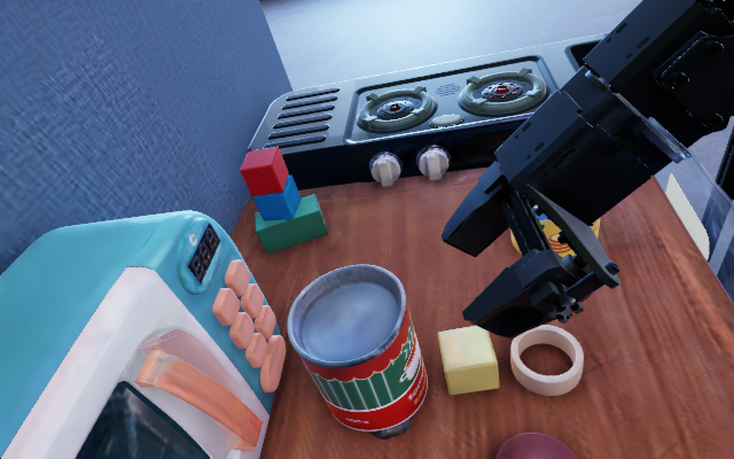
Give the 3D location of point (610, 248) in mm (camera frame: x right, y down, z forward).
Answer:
(185, 14, 344)

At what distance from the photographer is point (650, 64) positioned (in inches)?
5.98

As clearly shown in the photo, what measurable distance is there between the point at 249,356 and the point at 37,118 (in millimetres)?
190

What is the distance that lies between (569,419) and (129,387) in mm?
254

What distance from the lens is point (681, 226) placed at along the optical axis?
0.344 metres

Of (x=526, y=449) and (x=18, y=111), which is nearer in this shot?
(x=526, y=449)

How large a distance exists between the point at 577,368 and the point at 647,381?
0.140 ft

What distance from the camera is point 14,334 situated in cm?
18.5

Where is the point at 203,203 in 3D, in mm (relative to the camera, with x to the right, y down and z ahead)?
(-155, -24, 431)

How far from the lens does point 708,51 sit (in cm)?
14.1

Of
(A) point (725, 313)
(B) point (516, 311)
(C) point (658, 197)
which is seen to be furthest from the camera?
(C) point (658, 197)

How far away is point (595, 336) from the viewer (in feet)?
0.962

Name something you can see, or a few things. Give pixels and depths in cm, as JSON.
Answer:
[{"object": "yellow cube", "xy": [468, 372], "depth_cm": 26.7}, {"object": "ring", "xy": [553, 339], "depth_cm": 29.0}, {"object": "stove knob", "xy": [432, 164], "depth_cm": 43.9}, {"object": "green block", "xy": [283, 232], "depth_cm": 41.6}, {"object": "red cube", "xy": [265, 166], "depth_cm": 37.6}, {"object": "blue cube", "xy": [276, 205], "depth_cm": 40.1}]

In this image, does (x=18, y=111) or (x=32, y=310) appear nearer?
(x=32, y=310)

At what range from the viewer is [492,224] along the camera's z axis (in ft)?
0.793

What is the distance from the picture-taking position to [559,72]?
0.477 meters

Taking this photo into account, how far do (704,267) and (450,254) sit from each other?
17.6 centimetres

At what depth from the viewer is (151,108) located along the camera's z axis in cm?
37.2
